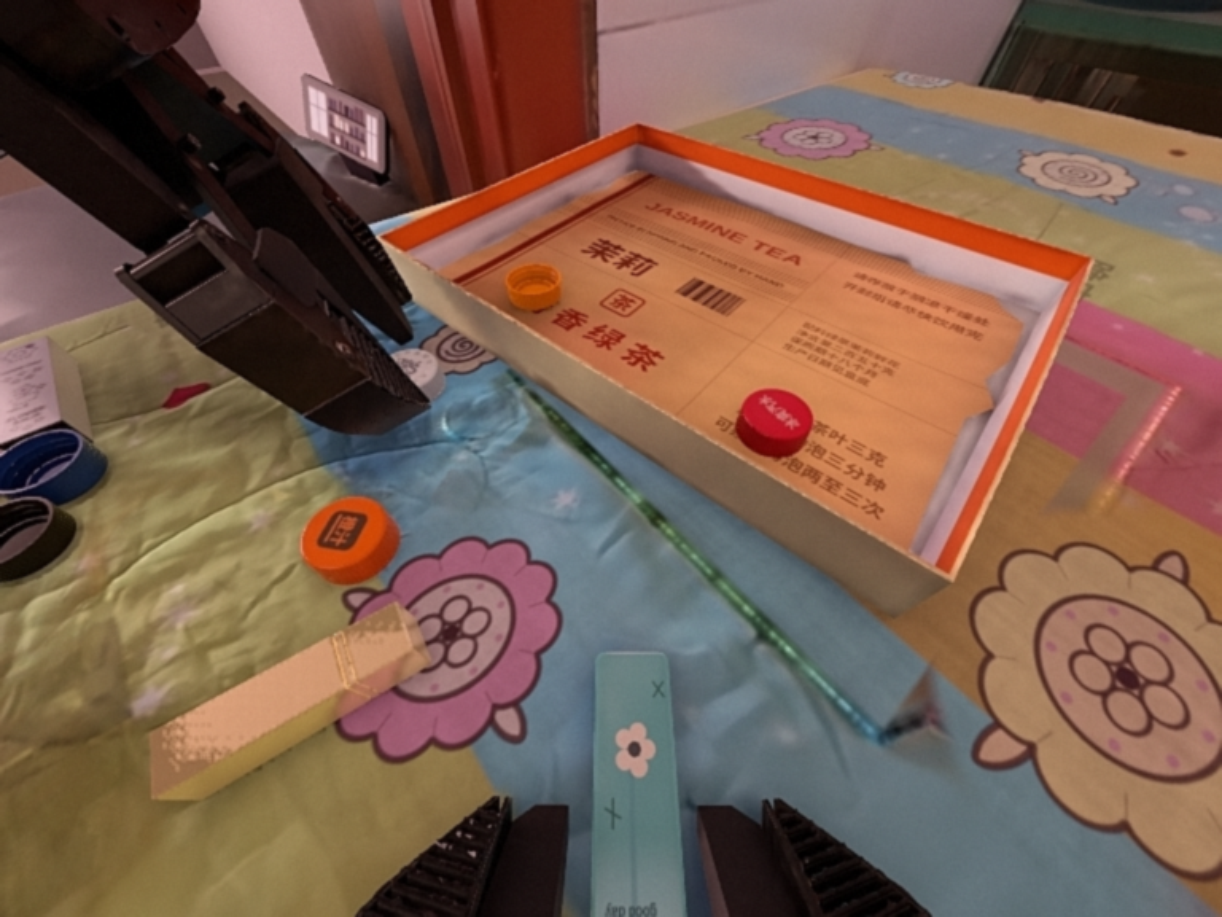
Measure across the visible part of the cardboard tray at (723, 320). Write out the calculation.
Real span ~ 31.5 cm
Edges: (463, 197), (1015, 448)
Apparent span = sqrt((1015 - 463)**2 + (448 - 197)**2) = 606 px
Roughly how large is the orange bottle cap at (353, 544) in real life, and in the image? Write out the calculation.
Real span ~ 3.2 cm
Edges: (319, 510), (380, 571)
Apparent span = sqrt((380 - 319)**2 + (571 - 510)**2) = 86 px
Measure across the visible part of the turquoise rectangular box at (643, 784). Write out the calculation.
Real span ~ 2.2 cm
Edges: (593, 784), (677, 784)
Apparent span = 677 - 593 = 84 px
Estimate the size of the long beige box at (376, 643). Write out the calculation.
Real span ~ 2.4 cm
Edges: (363, 617), (397, 682)
Apparent span = sqrt((397 - 363)**2 + (682 - 617)**2) = 73 px
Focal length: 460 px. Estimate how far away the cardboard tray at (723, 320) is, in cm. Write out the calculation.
Depth = focal length * real span / apparent span = 460 * 31.5 / 606 = 23.9 cm
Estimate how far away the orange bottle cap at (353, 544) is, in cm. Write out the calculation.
Depth = focal length * real span / apparent span = 460 * 3.2 / 86 = 17.1 cm
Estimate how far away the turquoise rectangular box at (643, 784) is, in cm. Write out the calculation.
Depth = focal length * real span / apparent span = 460 * 2.2 / 84 = 12.0 cm
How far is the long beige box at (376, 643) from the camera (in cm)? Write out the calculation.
Depth = focal length * real span / apparent span = 460 * 2.4 / 73 = 15.1 cm
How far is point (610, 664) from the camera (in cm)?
13.9
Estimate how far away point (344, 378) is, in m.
0.145
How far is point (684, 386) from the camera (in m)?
0.222
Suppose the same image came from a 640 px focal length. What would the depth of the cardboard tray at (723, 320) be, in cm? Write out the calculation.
Depth = focal length * real span / apparent span = 640 * 31.5 / 606 = 33.3 cm
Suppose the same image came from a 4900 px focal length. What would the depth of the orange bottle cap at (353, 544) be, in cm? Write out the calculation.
Depth = focal length * real span / apparent span = 4900 * 3.2 / 86 = 182.3 cm
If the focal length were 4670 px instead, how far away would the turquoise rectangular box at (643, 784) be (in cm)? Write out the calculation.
Depth = focal length * real span / apparent span = 4670 * 2.2 / 84 = 122.3 cm
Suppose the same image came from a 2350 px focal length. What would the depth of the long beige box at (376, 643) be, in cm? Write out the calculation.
Depth = focal length * real span / apparent span = 2350 * 2.4 / 73 = 77.3 cm
